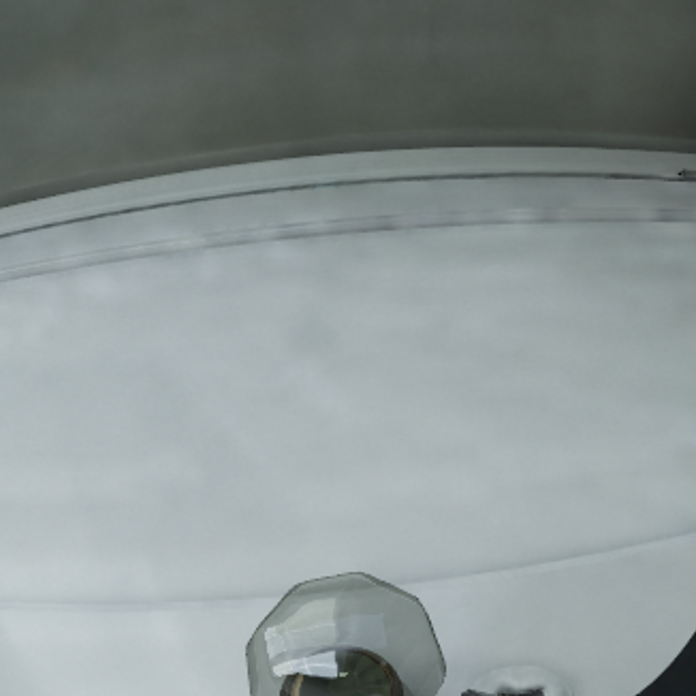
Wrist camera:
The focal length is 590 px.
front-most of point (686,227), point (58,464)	point (58,464)
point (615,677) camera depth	17.9 cm
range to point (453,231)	60.6 cm
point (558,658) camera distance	19.0 cm
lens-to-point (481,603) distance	21.5 cm
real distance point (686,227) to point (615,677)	60.5 cm
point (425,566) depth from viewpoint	24.9 cm
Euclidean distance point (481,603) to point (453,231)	45.4 cm
